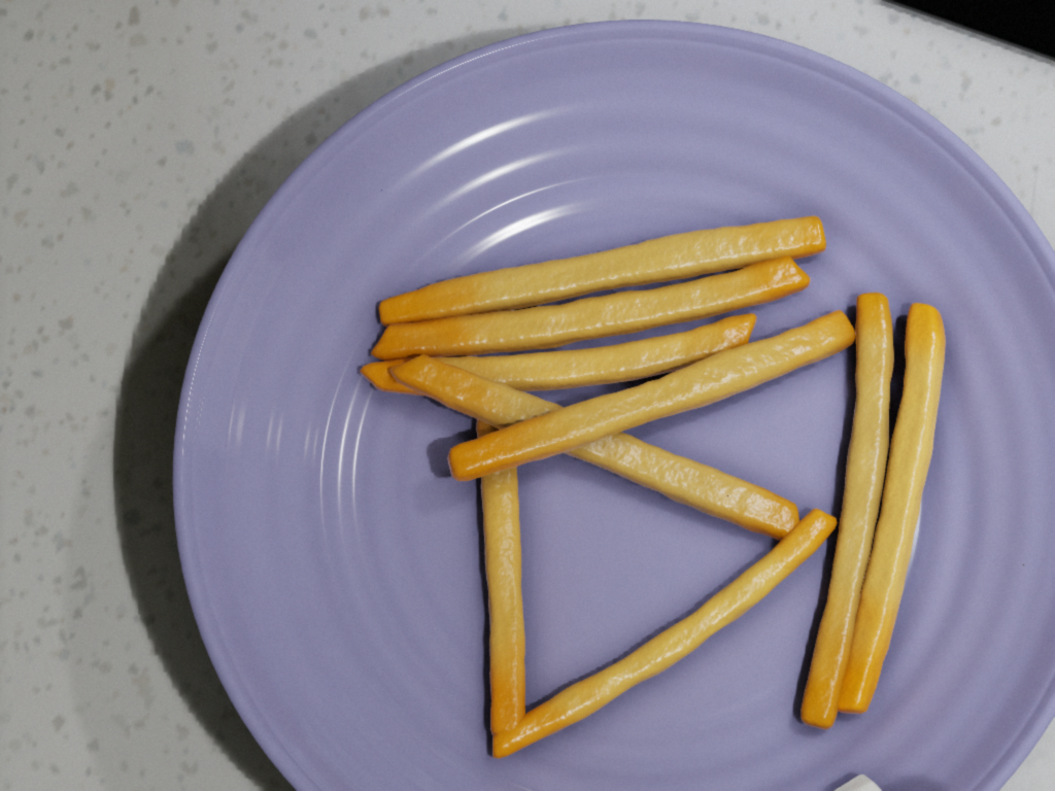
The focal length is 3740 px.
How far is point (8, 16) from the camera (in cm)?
86.5
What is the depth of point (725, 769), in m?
0.778
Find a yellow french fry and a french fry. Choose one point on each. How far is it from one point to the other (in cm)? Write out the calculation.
Yellow french fry: at (766, 244), depth ≈ 79.7 cm
French fry: at (869, 330), depth ≈ 79.2 cm
Difference across the image ≈ 2.8 cm
Depth difference = 79.7 − 79.2 = 0.5 cm
Distance = √(difference across the image² + depth difference²) = √(2.8² + 0.5²) = 2.8 cm
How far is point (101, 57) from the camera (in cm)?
86.3
